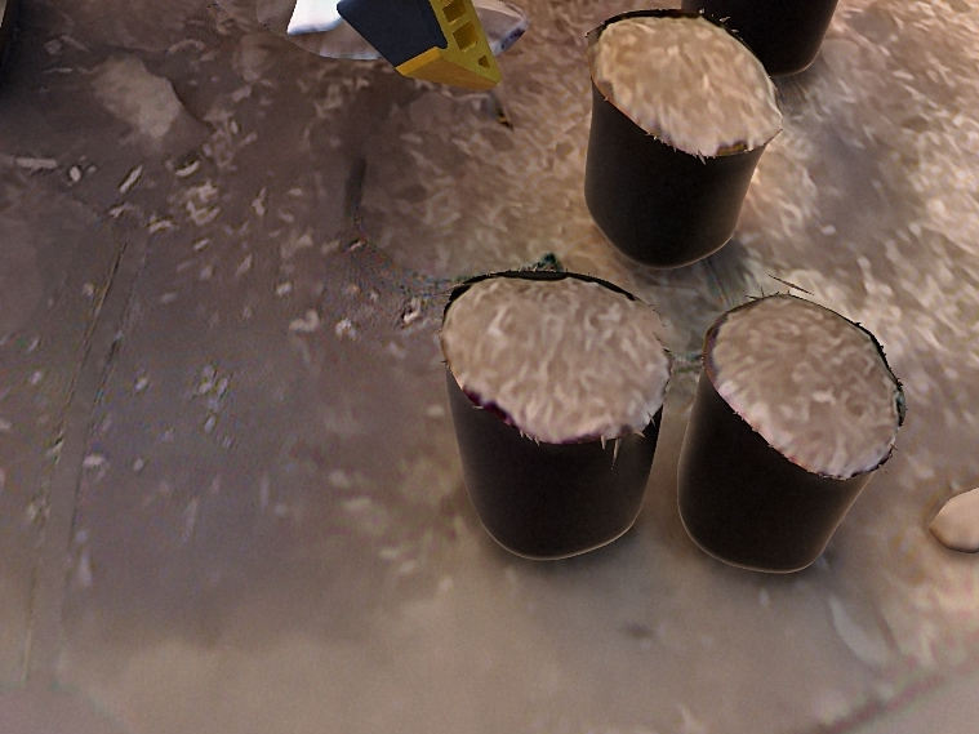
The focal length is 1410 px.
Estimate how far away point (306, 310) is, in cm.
74.3
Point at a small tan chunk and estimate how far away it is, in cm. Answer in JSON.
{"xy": [965, 529], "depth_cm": 69.3}
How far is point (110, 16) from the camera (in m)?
0.830
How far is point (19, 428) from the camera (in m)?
0.681
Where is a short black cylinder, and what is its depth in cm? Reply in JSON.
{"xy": [677, 65], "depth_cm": 69.9}
